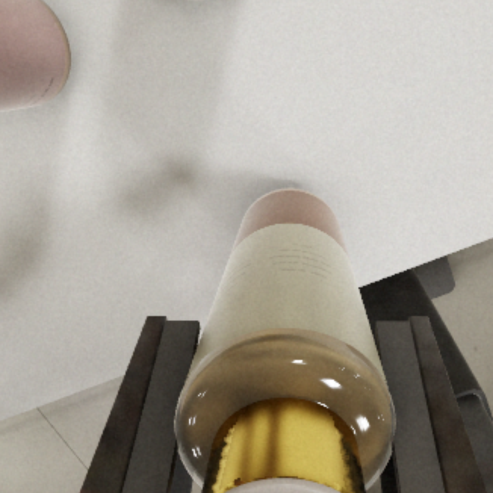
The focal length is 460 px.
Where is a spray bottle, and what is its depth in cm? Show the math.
Position in the image: (288, 389)
Endpoints: (186, 378), (385, 380)
Size in the image = √((385 − 186)² + (380 − 378)²) = 199 px
True size ≈ 3.6 cm
Distance from the camera = focal length × true size ÷ size in the image = 460 × 3.6 ÷ 199 = 8.3 cm
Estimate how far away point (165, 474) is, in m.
0.08
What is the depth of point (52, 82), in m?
0.16
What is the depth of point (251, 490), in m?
0.06
